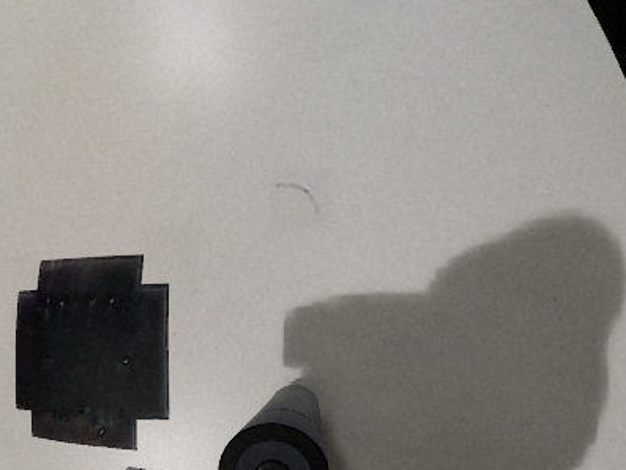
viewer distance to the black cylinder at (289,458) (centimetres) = 11
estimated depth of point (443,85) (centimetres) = 35
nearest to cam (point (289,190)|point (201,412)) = point (201,412)
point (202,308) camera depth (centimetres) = 30
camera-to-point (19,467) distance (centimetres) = 25
